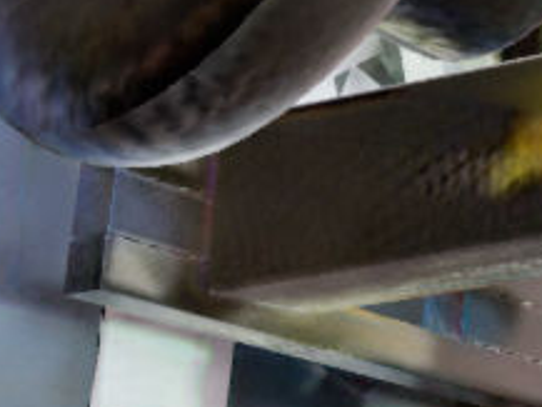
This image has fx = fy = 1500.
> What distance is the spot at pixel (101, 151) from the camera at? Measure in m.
The camera sees the spot at pixel (101, 151) at a depth of 0.085 m.
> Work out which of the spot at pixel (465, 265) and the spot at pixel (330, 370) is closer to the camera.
Of the spot at pixel (330, 370) and the spot at pixel (465, 265), the one nearer the lens is the spot at pixel (465, 265).
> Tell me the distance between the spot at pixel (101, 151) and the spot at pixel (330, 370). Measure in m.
The 3D distance between the spot at pixel (101, 151) and the spot at pixel (330, 370) comes to 0.195 m.
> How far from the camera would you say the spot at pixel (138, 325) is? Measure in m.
The picture puts the spot at pixel (138, 325) at a depth of 0.256 m.
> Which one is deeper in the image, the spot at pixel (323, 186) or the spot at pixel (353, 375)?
In terms of distance to the camera, between the spot at pixel (353, 375) and the spot at pixel (323, 186) the larger belongs to the spot at pixel (353, 375).
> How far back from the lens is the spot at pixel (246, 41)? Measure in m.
The depth of the spot at pixel (246, 41) is 0.075 m.
